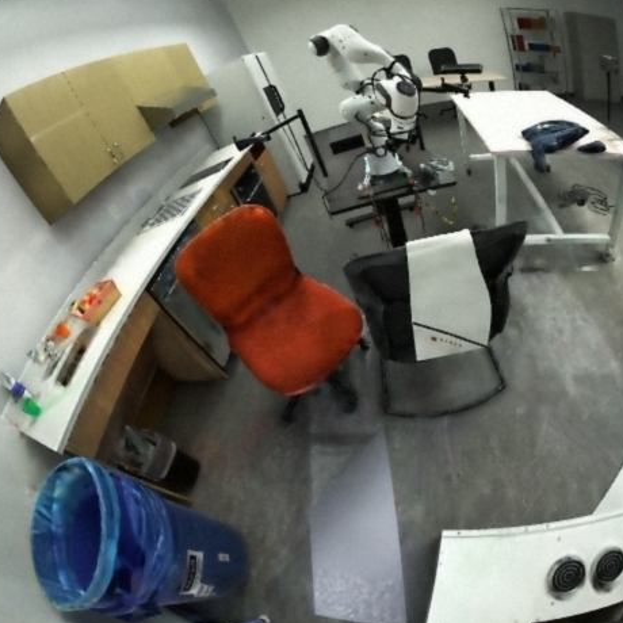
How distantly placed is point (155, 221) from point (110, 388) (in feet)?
4.356

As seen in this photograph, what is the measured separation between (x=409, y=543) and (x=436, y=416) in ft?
1.929

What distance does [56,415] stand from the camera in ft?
2.985

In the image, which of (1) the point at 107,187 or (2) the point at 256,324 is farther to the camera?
(1) the point at 107,187

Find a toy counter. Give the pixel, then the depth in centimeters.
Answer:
(527, 581), 44.0 centimeters

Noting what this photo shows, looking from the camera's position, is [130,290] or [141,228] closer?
[130,290]

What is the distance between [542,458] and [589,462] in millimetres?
249

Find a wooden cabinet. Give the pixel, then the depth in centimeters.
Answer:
(113, 113), 139.0 centimeters

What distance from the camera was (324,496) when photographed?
4.057 feet

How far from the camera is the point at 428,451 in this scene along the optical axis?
1.212m

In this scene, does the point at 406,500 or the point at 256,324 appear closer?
the point at 406,500

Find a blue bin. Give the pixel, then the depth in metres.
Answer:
(110,536), 0.547 metres

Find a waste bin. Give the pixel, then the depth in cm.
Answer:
(171,469), 134.7 cm

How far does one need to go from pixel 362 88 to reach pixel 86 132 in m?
1.501

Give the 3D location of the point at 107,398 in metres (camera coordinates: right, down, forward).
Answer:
(-0.848, 0.362, 1.061)

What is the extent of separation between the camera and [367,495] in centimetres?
117.7

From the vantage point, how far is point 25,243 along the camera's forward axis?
116.1 cm

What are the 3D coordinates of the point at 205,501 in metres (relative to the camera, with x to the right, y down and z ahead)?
(-0.570, 1.025, 1.383)

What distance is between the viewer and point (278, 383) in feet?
3.777

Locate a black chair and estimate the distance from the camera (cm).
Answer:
(390, 328), 111.2 cm

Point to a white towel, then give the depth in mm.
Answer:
(438, 316), 810 mm

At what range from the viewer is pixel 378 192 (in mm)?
1304

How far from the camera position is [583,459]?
0.863 meters
